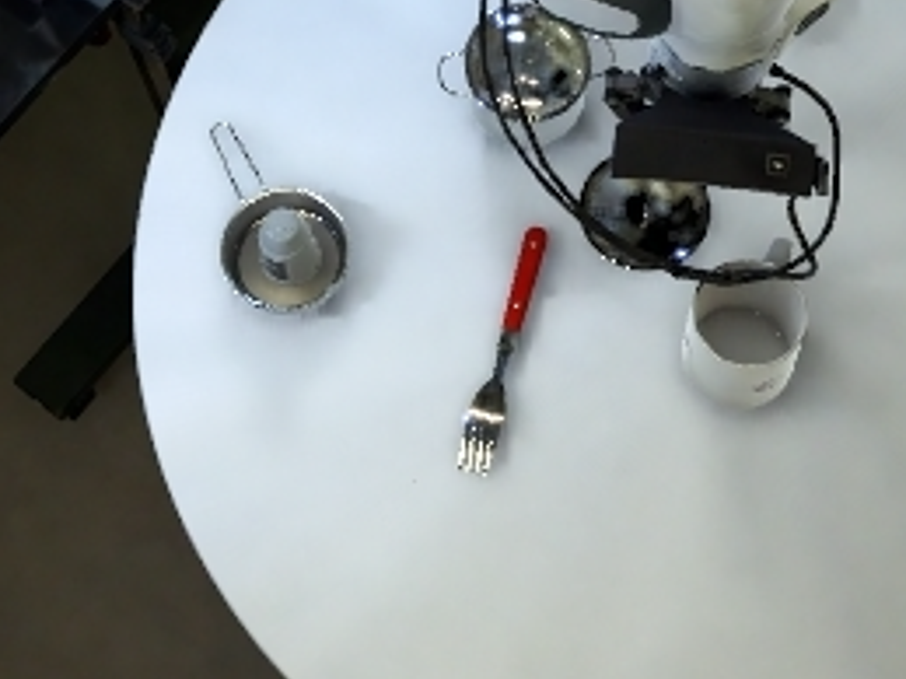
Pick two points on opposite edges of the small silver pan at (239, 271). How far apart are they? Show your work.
Real size ≈ 9.1 cm
Opposite edges: (234, 287), (303, 189)
Apparent size = √((303 − 234)² + (287 − 189)²) = 120 px
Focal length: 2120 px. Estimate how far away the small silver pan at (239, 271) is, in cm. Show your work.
Distance = focal length × real size ÷ apparent size = 2120 × 9.1 ÷ 120 = 160.8 cm
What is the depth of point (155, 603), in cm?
225.9
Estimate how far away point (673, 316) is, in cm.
158.4
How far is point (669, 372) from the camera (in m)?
1.567
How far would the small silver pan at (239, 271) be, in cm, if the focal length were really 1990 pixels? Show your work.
Distance = focal length × real size ÷ apparent size = 1990 × 9.1 ÷ 120 = 150.9 cm
